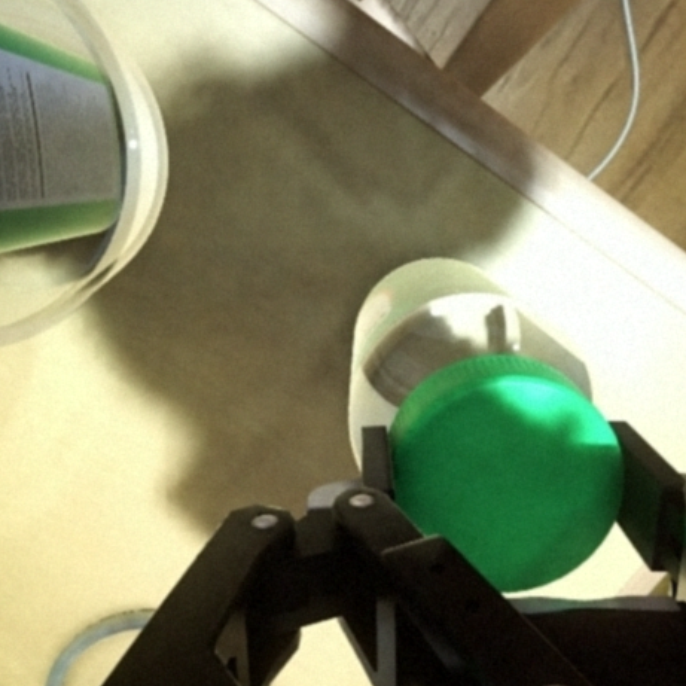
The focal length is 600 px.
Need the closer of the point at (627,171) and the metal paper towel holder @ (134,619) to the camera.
The closer one is the metal paper towel holder @ (134,619).
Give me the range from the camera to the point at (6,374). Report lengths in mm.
It's 321 mm away.
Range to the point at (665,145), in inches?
I'd say 39.5 in.
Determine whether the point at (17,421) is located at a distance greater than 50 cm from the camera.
No
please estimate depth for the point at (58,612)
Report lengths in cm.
It's roughly 35.9 cm from the lens.
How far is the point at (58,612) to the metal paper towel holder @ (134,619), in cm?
They're about 4.7 cm apart.
